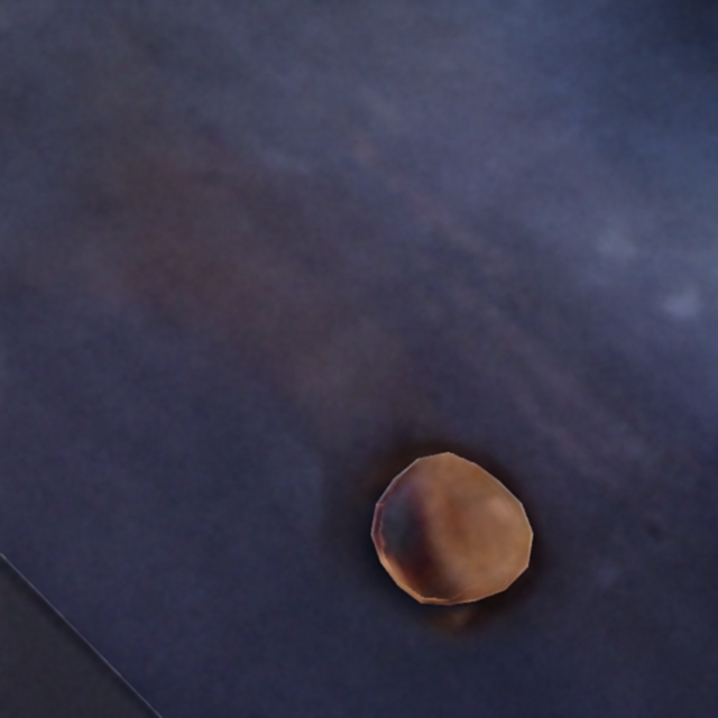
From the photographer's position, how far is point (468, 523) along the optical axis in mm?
645

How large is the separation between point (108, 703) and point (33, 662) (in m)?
0.01

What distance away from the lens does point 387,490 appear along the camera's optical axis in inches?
25.79

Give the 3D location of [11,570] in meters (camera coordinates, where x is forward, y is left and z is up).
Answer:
(0.405, 0.052, -0.032)

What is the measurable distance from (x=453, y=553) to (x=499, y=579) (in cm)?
1.3

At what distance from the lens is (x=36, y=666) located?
1.309 ft

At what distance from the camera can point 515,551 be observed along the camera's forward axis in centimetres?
64.4

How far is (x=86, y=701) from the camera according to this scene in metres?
0.40

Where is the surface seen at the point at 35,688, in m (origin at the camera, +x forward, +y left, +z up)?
(0.398, 0.048, -0.048)

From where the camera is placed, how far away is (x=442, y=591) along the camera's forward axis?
0.64 metres

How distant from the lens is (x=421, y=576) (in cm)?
64.3

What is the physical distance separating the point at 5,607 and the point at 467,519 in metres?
0.26

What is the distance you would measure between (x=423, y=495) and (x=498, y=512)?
0.02 m

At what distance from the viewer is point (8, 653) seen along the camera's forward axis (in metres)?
0.40

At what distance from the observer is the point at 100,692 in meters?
0.40

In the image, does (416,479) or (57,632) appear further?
(416,479)

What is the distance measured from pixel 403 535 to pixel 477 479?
23 mm

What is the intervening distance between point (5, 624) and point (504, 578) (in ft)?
0.85

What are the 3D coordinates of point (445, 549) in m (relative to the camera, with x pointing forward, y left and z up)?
(0.643, -0.021, -0.045)

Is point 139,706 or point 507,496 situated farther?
point 507,496
